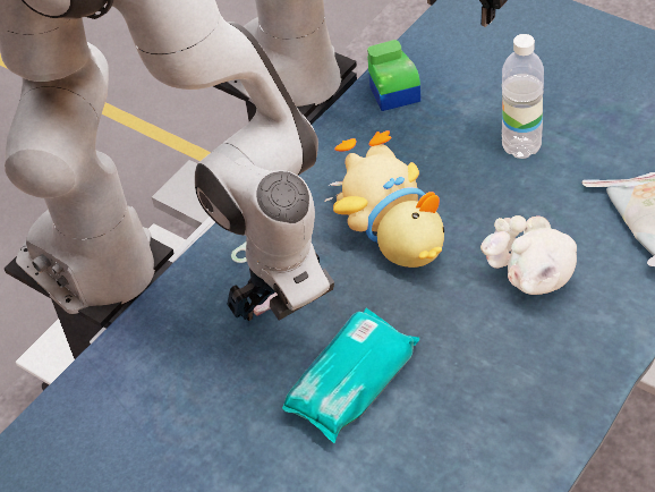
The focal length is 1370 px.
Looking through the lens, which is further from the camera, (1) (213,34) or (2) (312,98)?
(2) (312,98)

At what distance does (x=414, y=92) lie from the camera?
7.522 feet

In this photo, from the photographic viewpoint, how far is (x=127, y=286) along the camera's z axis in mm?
2066

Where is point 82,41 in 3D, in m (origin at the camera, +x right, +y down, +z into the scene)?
(-0.313, -0.261, 1.751)

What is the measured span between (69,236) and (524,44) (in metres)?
0.727

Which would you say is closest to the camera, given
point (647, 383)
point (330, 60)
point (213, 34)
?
point (213, 34)

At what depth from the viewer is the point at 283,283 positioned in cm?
185.6

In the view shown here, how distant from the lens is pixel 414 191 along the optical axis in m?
2.056

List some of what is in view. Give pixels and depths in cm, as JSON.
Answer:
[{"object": "clear water bottle", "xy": [516, 120], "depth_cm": 213.9}, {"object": "white printed snack bag", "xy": [645, 208], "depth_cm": 206.9}, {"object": "yellow duck toy", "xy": [390, 183], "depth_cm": 204.8}]

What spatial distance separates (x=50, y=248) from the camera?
204.8cm

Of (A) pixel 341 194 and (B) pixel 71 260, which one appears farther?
(A) pixel 341 194

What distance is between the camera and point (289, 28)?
7.248ft

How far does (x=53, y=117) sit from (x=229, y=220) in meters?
0.265

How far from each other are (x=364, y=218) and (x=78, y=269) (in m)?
0.429

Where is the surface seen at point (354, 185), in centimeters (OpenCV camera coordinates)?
(4.0, -9.2, 207.5)

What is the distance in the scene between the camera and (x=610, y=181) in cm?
214.0

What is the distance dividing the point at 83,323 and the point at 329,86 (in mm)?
577

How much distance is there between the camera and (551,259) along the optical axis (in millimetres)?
1965
